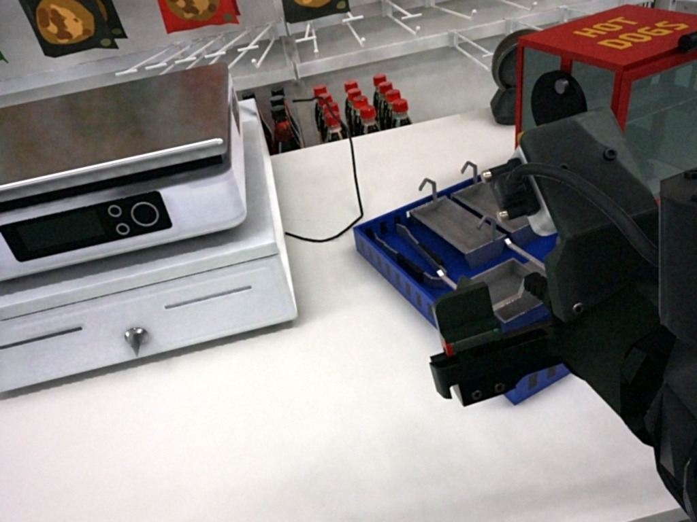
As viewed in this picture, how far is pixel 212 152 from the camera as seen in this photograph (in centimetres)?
45.0

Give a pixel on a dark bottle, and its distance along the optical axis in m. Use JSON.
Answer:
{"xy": [280, 118], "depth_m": 1.159}

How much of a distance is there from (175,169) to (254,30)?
2.785 feet

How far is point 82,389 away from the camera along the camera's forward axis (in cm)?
53.8

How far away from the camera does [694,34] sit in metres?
0.486

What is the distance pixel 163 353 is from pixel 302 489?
231 millimetres

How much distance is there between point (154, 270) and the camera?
49.0 centimetres

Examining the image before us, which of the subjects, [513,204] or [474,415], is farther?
[474,415]

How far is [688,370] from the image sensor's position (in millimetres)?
164

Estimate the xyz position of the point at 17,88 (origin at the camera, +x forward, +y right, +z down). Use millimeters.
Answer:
(1172, -722, -378)

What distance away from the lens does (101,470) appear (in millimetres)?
456

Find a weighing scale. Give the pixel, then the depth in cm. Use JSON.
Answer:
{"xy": [150, 126], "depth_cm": 49.5}

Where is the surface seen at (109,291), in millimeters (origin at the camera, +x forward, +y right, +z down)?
(493, -219, 28)

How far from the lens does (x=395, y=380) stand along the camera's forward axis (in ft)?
1.588

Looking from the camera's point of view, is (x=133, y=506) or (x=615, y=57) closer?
(x=133, y=506)

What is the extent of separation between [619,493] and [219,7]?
1.025 metres

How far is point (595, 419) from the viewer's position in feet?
1.381

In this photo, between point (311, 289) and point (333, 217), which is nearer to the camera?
point (311, 289)

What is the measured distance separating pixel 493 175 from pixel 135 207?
1.108ft

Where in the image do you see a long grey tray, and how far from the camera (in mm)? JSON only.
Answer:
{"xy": [472, 244], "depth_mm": 596}
